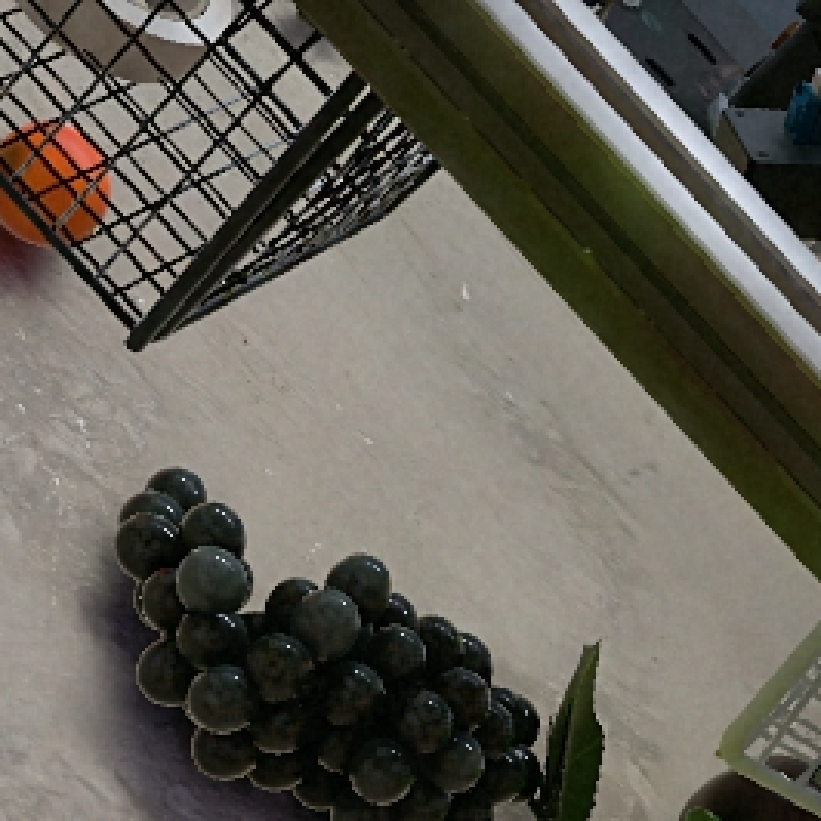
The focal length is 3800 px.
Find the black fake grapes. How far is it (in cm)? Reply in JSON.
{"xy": [396, 680], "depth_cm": 111.9}
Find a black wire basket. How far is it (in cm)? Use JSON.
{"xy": [270, 199], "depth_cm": 71.9}
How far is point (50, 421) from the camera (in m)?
1.178
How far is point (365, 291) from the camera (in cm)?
132.2
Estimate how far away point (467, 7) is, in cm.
64.9
